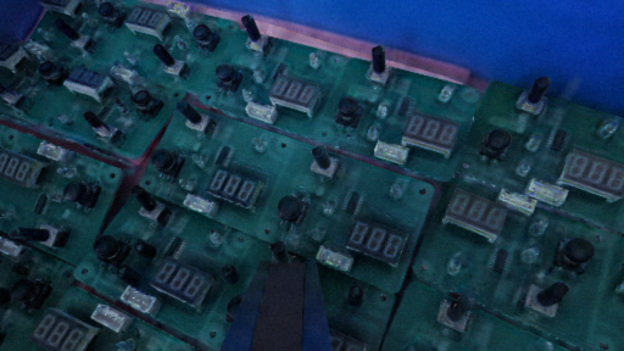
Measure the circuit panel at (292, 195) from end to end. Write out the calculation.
Actual span ~ 13.1 cm
Edge pixels: (156, 147), (418, 240)
Apparent span = sqrt((418 - 156)**2 + (240 - 147)**2) = 278 px
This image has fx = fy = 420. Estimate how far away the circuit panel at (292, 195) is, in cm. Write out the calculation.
Distance = focal length * actual span / apparent span = 420 * 13.1 / 278 = 19.8 cm
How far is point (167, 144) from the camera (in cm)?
21.7
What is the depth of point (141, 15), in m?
0.246
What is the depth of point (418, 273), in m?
0.178
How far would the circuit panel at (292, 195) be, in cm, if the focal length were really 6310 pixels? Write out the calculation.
Distance = focal length * actual span / apparent span = 6310 * 13.1 / 278 = 297.3 cm
